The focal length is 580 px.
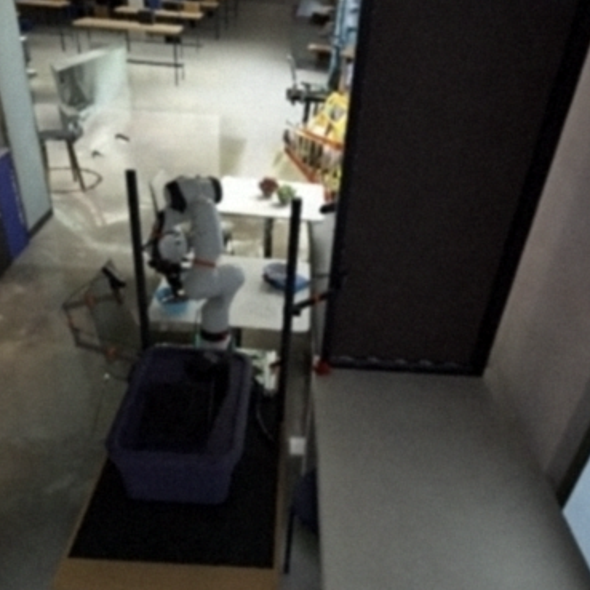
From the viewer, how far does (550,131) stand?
6.146ft

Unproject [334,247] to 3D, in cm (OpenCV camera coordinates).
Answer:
(13.8, -15.8, 204.6)

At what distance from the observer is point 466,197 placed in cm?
198.2

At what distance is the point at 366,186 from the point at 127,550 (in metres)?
1.351

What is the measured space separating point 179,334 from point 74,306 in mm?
832

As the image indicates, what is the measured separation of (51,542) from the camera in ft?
7.871

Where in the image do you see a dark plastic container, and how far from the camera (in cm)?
(123, 450), 161.9 cm

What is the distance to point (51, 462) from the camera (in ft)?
9.276

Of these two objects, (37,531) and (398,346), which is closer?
(398,346)

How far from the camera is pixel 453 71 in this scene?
1812 millimetres

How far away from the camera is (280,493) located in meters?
1.802

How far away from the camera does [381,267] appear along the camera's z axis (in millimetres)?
2098

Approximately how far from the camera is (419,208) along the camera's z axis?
200.0 cm

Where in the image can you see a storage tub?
[207, 485]

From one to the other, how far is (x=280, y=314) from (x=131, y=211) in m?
1.081

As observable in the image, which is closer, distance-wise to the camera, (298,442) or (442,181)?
(442,181)

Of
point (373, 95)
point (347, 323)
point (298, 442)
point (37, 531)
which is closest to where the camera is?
point (373, 95)

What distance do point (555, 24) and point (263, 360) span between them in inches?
58.65

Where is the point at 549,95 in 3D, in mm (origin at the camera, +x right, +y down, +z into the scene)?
(760, -584, 1841)
